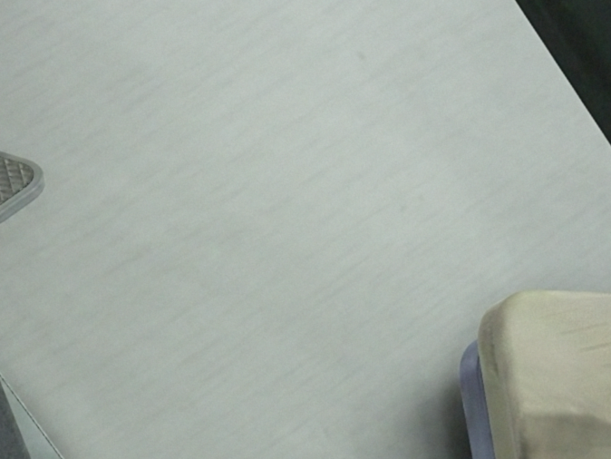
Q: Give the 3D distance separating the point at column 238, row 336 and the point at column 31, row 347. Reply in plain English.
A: Roughly 0.064 metres in a straight line.
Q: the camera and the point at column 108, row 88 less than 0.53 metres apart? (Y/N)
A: N
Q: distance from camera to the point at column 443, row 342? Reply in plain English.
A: Around 0.913 metres.
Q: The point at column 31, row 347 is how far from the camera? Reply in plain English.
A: Roughly 0.839 metres.
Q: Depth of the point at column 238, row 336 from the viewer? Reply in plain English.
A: It's about 0.875 metres away.
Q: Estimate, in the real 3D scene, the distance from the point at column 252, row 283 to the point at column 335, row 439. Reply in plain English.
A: Best guess: 0.048 metres.
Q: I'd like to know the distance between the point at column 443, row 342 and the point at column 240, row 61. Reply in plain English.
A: They're about 0.097 metres apart.
